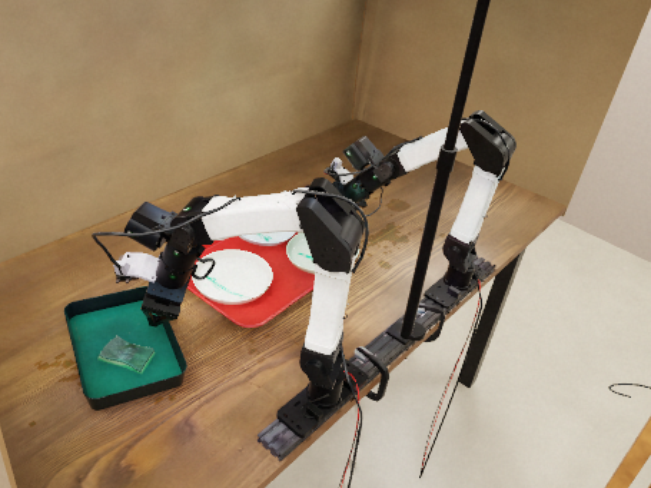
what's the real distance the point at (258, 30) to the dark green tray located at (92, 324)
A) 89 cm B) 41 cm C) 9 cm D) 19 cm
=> A)
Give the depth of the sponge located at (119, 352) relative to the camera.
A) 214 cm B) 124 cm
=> B)
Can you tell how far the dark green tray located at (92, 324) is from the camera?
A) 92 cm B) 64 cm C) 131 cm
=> C)
